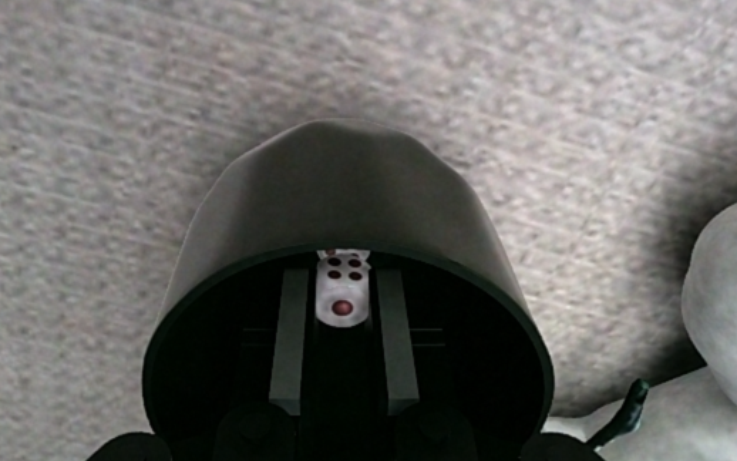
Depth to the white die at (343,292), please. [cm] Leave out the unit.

13.7

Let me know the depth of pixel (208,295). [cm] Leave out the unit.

16.1

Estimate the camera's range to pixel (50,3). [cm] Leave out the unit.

15.0

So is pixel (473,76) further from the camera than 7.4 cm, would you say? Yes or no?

Yes

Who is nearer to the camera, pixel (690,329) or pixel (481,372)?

pixel (481,372)

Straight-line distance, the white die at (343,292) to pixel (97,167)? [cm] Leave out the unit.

7.9

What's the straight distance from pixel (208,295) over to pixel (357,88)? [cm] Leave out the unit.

6.0

